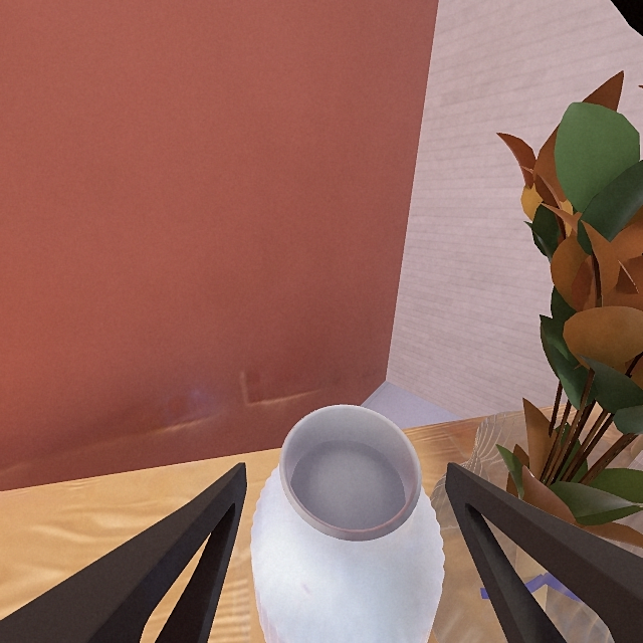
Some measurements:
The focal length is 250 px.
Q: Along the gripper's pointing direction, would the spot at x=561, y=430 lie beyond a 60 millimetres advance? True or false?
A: False.
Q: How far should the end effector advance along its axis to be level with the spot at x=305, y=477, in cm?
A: Around 4.9 centimetres forward.
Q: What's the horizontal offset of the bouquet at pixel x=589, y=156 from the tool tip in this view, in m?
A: That's 0.092 metres to the right.
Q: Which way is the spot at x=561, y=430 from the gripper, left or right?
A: Easy: right.
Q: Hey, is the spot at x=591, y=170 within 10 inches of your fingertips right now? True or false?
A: True.
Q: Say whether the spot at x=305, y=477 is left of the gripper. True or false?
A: True.
